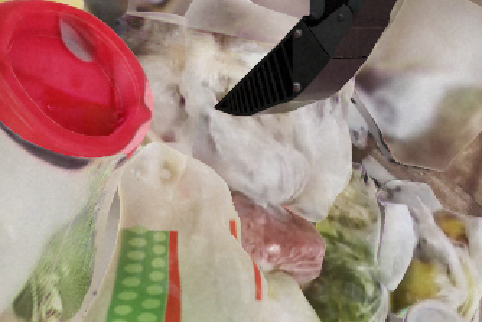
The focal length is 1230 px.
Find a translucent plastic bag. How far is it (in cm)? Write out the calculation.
Position in the image: (462, 74)
Opposite edges: (388, 148), (481, 7)
Span in the image = √((481 − 388)² + (148 − 7)²) = 169 px
Actual span ≈ 15.8 cm
Distance = focal length × actual span / span in the image = 1230 × 15.8 / 169 = 115.0 cm
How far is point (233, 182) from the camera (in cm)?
89.8
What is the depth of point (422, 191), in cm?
115.6
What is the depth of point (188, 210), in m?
0.660
